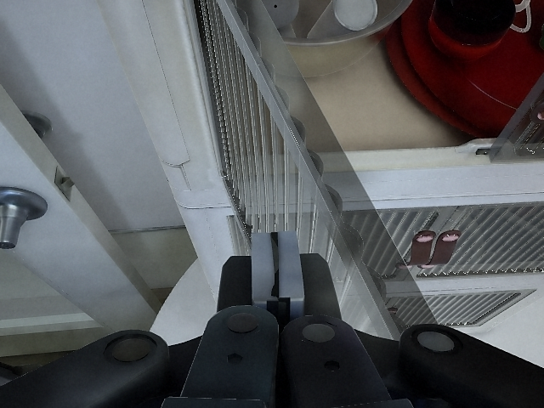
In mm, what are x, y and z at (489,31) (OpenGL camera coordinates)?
(176, 140, -387)

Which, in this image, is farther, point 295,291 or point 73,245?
point 73,245

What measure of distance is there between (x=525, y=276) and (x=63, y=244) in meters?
0.725

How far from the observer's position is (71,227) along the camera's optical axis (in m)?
0.786

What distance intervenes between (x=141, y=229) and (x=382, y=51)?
2.665 ft

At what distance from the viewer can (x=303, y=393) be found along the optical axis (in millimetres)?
65

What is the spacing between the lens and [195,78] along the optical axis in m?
0.250

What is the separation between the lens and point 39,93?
70.2 centimetres

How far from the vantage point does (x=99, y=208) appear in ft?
3.356

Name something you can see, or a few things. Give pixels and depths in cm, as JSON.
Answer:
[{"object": "red round container", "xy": [455, 48], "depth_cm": 40.8}]

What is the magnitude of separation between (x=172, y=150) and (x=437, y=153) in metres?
0.189

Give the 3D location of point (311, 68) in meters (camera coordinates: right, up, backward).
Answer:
(0.032, 0.111, -0.389)

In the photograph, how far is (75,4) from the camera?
0.574 meters

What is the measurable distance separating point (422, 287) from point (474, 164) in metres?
0.302

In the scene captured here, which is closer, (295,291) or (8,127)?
(295,291)

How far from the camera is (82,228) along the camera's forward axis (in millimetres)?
792

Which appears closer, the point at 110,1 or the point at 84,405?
the point at 84,405

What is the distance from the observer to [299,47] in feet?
1.185
